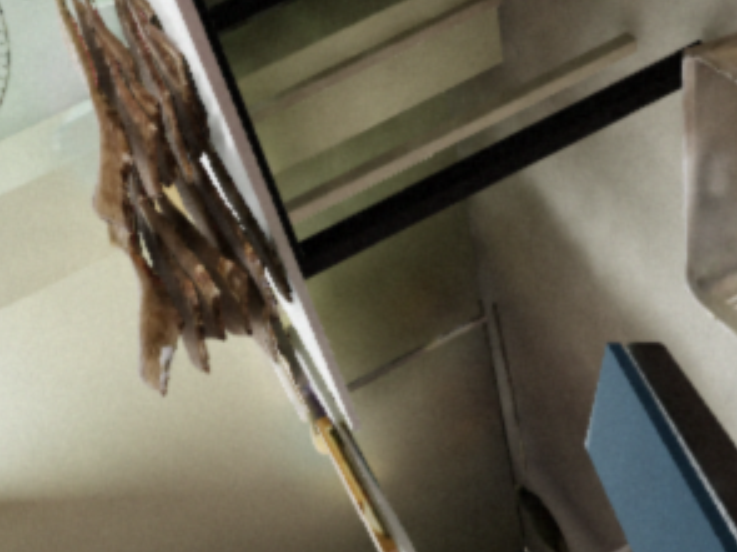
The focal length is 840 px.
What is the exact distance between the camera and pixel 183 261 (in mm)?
808

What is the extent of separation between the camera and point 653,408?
0.385ft

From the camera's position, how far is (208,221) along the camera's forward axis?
34.56 inches

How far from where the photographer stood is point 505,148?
119.2cm

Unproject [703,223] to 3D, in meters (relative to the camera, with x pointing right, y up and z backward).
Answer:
(0.445, 0.073, -1.175)

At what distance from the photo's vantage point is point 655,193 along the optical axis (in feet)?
5.219

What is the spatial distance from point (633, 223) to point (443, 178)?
0.690 meters

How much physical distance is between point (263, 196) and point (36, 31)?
3.483ft

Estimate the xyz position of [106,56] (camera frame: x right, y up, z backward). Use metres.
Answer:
(-0.257, 0.215, -0.792)

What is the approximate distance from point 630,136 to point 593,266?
496mm

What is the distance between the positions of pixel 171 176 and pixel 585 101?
0.692m

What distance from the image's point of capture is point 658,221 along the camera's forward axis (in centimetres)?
163.3

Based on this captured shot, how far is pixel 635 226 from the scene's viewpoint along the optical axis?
1723mm

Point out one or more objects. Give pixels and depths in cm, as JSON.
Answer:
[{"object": "brown sheet", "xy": [168, 163], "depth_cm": 74.8}]

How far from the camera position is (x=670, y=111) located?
1.417 meters
